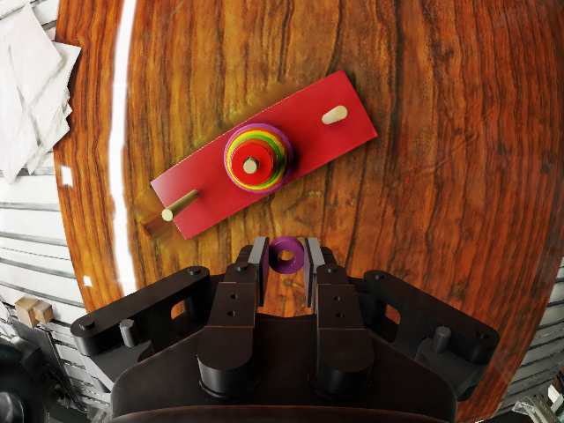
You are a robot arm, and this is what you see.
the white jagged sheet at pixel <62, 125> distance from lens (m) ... 0.216
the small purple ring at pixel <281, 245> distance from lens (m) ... 0.152
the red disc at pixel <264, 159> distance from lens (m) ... 0.168
